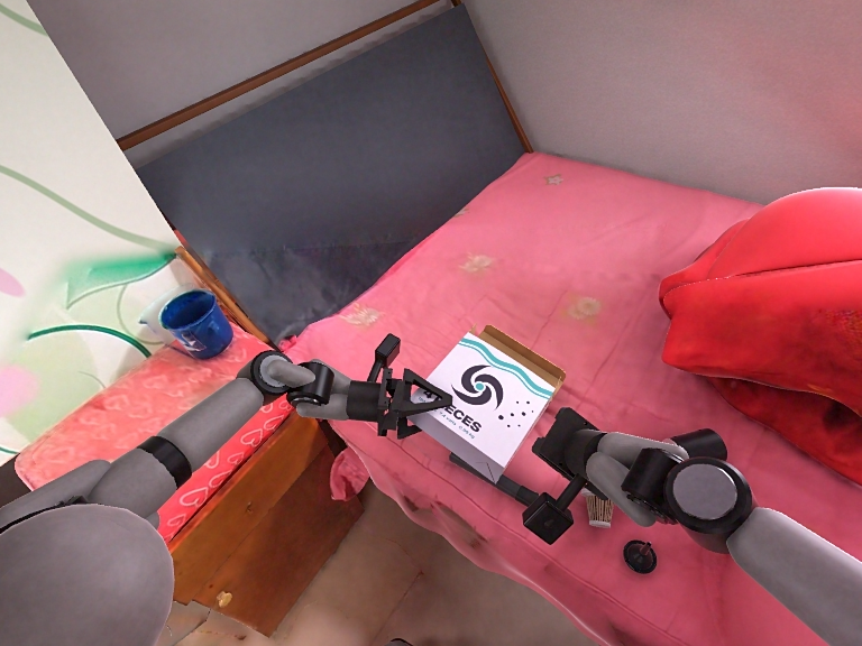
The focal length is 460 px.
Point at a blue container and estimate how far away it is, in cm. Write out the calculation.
Position in the image: (210, 325)
Opposite edges: (174, 296), (226, 348)
Size in pixels = √((226 - 174)² + (348 - 296)²) = 74 px
True size ≈ 12.4 cm
Distance = focal length × true size / size in pixels = 460 × 12.4 / 74 = 77.1 cm
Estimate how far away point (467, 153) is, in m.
1.215
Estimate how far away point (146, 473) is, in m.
0.465
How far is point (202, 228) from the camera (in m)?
0.825
